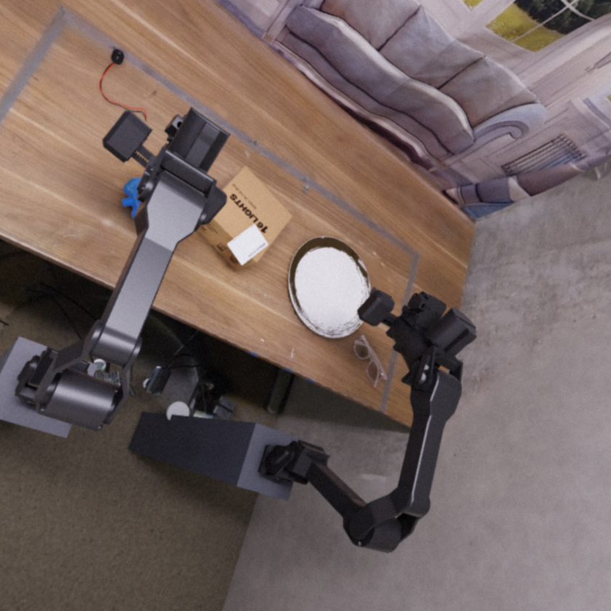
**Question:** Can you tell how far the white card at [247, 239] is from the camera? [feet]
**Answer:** 3.4 ft.

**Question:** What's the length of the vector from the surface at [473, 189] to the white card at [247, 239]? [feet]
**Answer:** 2.7 ft.

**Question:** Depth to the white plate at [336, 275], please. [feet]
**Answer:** 4.2 ft.

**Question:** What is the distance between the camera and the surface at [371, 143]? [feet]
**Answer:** 4.7 ft.

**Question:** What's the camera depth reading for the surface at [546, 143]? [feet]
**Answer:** 4.2 ft.

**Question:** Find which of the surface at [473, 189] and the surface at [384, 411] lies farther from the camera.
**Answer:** The surface at [473, 189].

